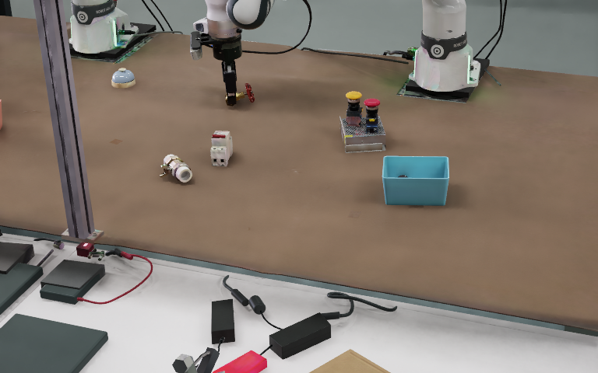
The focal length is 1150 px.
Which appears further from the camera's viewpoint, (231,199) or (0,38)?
(0,38)

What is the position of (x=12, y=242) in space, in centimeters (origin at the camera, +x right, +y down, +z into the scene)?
(-59.7, 11.8, 239.9)

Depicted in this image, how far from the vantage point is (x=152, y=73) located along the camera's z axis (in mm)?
3245

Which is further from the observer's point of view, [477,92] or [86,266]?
[477,92]

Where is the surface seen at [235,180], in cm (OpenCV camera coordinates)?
(-14.6, -1.3, 264.3)

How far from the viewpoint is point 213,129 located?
289.6 cm

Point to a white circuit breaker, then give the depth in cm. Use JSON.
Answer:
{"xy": [218, 147], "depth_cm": 270.0}

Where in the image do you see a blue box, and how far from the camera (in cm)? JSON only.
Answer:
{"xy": [430, 173], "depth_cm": 257.0}

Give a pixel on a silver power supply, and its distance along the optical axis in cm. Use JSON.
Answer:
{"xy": [351, 138], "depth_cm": 273.5}

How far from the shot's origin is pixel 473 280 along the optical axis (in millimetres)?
2231

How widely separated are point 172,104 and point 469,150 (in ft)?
2.66

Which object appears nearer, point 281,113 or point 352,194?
point 352,194

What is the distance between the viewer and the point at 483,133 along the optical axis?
2817mm

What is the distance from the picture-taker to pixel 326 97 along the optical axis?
3.05m

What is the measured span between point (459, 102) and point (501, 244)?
2.358 ft

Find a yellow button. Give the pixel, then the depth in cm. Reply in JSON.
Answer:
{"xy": [355, 113], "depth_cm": 277.0}

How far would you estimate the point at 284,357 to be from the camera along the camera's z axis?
204.9 cm

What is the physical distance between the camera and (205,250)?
236.9 cm

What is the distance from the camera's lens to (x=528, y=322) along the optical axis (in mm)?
2128

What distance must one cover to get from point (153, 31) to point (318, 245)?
140.8 cm

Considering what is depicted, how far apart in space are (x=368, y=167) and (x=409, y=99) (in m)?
0.41
